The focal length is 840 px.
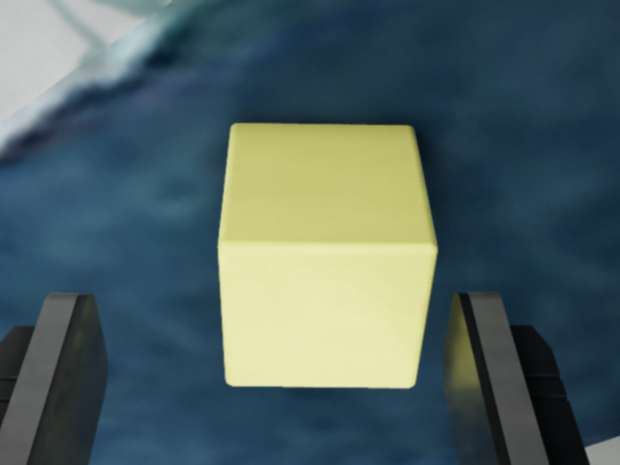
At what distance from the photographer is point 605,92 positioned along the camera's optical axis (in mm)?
148

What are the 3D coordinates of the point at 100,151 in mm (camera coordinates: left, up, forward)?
(39, 15, 155)

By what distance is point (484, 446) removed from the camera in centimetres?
11.7

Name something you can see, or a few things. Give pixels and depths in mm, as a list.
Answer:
- small yellow cube (364,292): 132 mm

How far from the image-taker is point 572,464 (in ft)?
0.376

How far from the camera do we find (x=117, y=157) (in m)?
0.156

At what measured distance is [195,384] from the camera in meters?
0.198

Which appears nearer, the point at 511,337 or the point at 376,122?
the point at 511,337

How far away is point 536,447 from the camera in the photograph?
112 mm

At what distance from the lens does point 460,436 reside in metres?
0.134

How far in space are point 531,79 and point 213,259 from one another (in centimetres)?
7.2

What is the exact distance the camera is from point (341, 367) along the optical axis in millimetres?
143

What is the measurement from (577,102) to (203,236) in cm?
7.6

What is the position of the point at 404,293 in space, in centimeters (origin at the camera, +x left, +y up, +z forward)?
(-1.5, -1.0, 13.2)

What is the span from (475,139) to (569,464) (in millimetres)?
63

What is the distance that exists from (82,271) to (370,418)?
0.263 ft

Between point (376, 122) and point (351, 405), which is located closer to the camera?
point (376, 122)

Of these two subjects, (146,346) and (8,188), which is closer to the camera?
(8,188)
